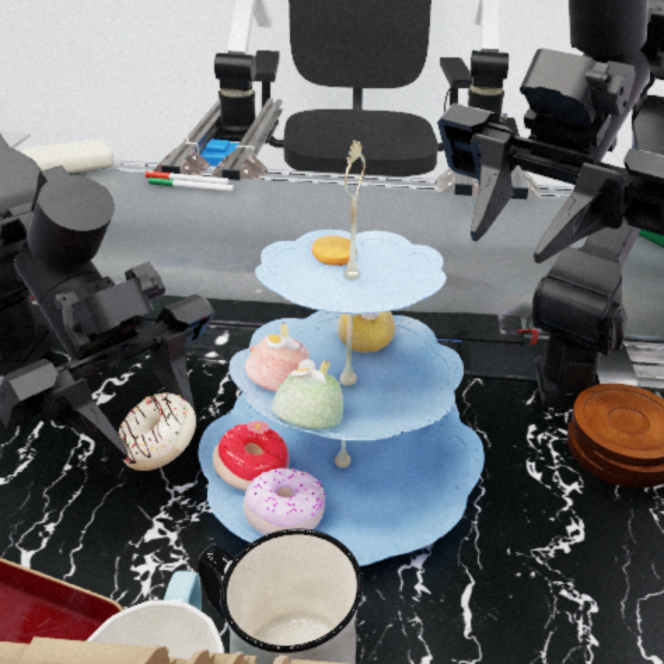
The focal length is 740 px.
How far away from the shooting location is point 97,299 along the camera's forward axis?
23.82 inches

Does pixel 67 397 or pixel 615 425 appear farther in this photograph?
pixel 615 425

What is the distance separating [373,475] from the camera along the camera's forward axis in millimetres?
708

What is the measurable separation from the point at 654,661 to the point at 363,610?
222 mm

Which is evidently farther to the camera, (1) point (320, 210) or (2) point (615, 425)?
(1) point (320, 210)

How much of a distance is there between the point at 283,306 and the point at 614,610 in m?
0.527

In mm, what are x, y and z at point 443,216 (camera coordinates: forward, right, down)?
(1173, 181, -188)

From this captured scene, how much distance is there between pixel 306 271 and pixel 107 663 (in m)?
0.336

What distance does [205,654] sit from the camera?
1.145ft

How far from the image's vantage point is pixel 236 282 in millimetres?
1002

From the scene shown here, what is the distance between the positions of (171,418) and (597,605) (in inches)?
14.87

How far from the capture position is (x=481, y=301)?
0.964m

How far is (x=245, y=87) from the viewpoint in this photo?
145.3cm

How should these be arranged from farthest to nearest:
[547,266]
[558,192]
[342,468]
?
[558,192] → [547,266] → [342,468]

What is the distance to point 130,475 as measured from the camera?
718 millimetres

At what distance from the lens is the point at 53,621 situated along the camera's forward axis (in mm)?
595

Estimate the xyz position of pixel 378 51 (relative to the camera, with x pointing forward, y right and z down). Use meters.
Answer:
(2.345, 0.152, -0.926)
